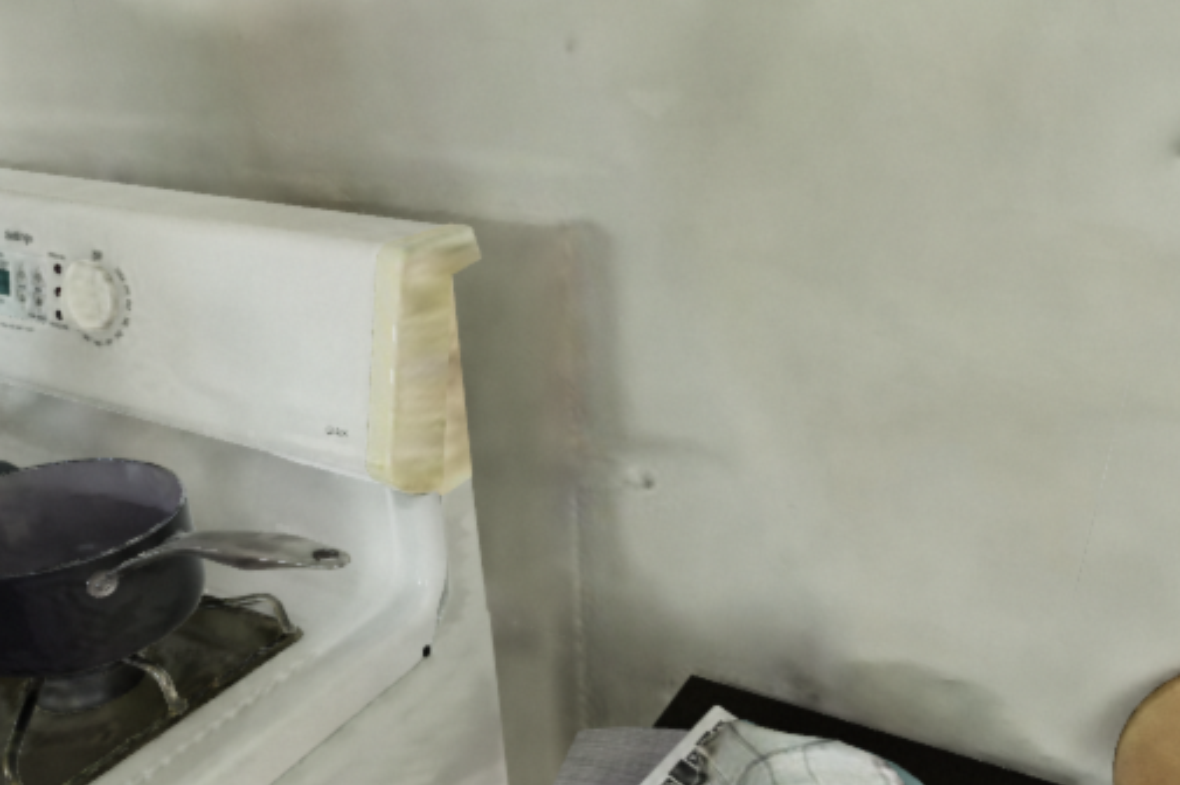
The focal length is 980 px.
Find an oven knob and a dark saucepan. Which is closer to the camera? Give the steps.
Oven knob: pixel (87, 307), depth ≈ 74.0 cm
Dark saucepan: pixel (1, 610), depth ≈ 58.2 cm
Comparison: 58.2 < 74.0
Answer: dark saucepan
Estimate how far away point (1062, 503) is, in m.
0.73
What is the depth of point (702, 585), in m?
0.92
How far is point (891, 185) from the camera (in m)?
0.69
